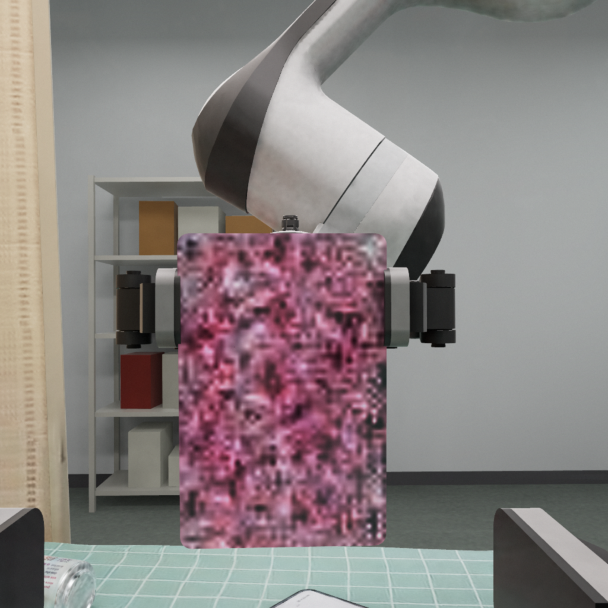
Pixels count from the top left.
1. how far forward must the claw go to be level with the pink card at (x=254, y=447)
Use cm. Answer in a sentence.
In the gripper's forward direction, the gap from the tips to the pink card at (x=254, y=447) measures 6.2 cm.
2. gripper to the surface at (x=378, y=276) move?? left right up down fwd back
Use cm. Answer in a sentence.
The fingertips will meet the surface at (x=378, y=276) after a gripper-frame move of 2.7 cm to the right, 5.2 cm up and 6.2 cm forward.
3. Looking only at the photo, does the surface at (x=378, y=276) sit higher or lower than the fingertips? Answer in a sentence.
In the photo, the surface at (x=378, y=276) appears higher than the fingertips.
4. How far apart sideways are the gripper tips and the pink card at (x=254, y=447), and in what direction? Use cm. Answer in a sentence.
Seen from the wrist camera, the pink card at (x=254, y=447) is offset from the fingertips by 0.8 cm to the left.
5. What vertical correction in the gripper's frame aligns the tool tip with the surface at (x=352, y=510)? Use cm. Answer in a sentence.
The up/down offset of the surface at (x=352, y=510) from the tool axis, in the gripper frame, is 1.2 cm down.
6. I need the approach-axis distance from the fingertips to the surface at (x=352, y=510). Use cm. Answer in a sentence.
The axial distance from the jaws to the surface at (x=352, y=510) is 6.4 cm.
